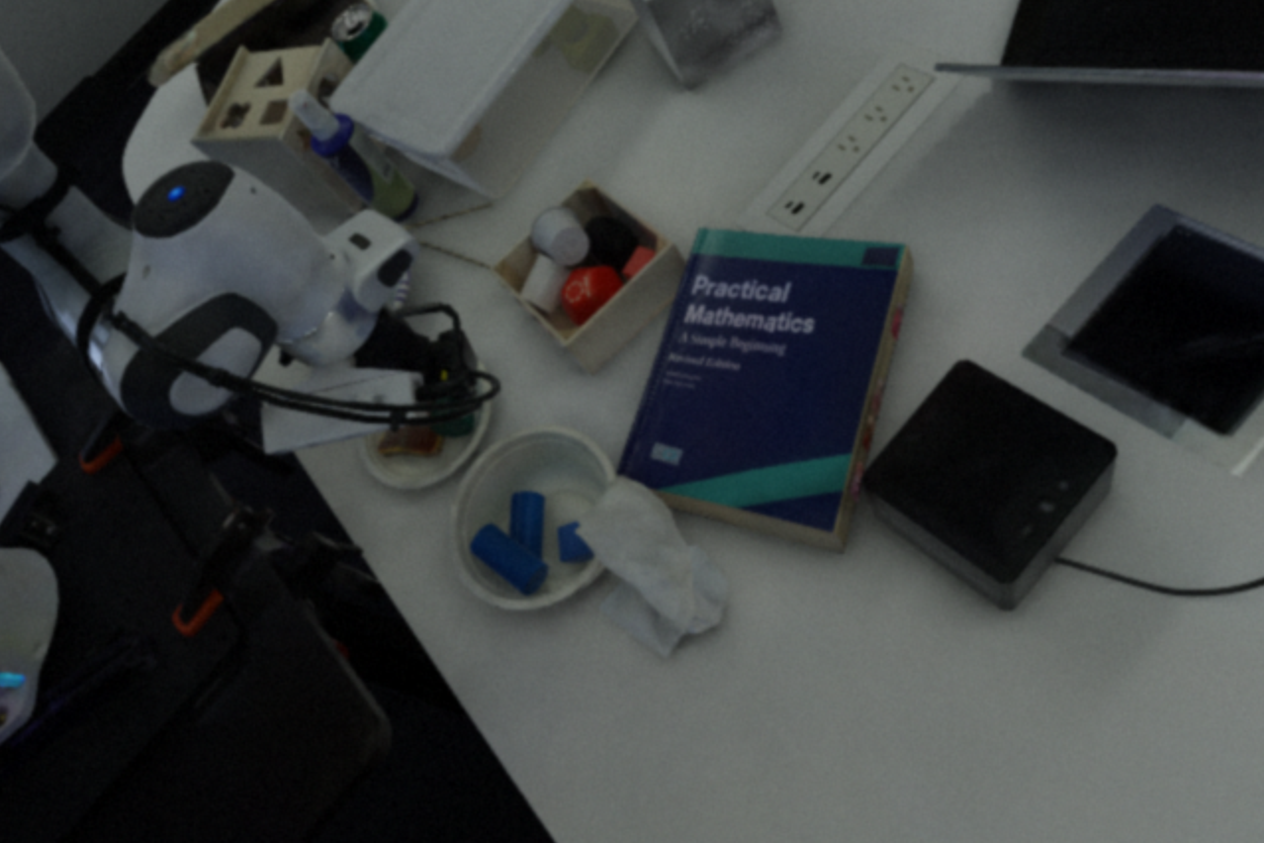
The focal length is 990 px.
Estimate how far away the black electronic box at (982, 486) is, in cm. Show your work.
Physical size ≈ 13.2 cm
Edges: (929, 558), (1045, 404)
Size in pixels = sqrt((1045 - 929)^2 + (558 - 404)^2) = 193 px
Depth = focal length * physical size / size in pixels = 990 * 13.2 / 193 = 67.7 cm
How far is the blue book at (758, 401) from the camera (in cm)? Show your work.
Physical size ≈ 24.5 cm
Edges: (727, 524), (801, 237)
Size in pixels = sqrt((801 - 727)^2 + (524 - 237)^2) = 296 px
Depth = focal length * physical size / size in pixels = 990 * 24.5 / 296 = 81.9 cm
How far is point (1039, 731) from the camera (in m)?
0.634
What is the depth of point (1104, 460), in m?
0.628
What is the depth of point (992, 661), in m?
0.664
